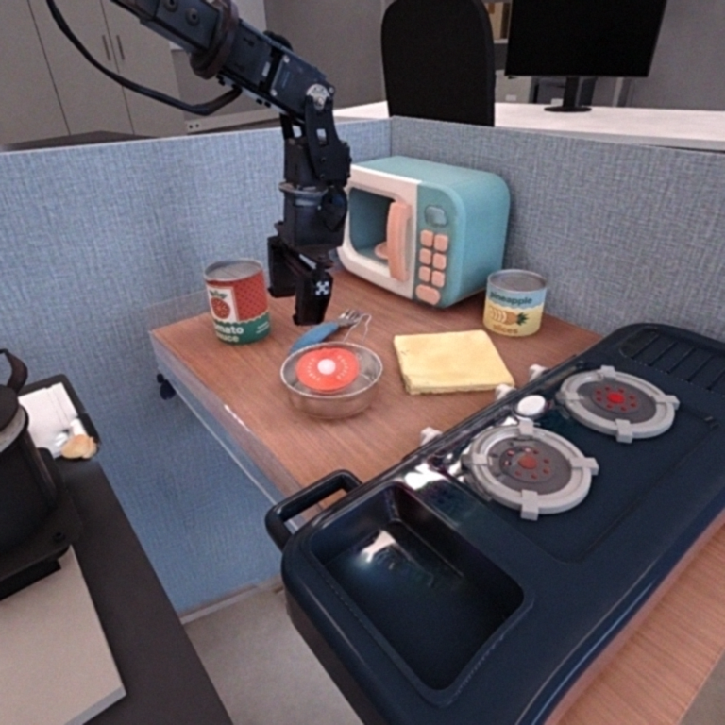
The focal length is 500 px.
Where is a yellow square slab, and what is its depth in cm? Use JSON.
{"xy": [447, 372], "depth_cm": 50.8}
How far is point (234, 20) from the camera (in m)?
0.298
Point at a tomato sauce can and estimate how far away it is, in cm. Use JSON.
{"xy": [239, 311], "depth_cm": 55.6}
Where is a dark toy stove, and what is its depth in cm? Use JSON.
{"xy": [588, 524], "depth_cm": 30.4}
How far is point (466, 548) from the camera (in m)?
0.294
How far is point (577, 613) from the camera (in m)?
0.254
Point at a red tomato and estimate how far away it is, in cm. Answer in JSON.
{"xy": [315, 363], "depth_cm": 48.3}
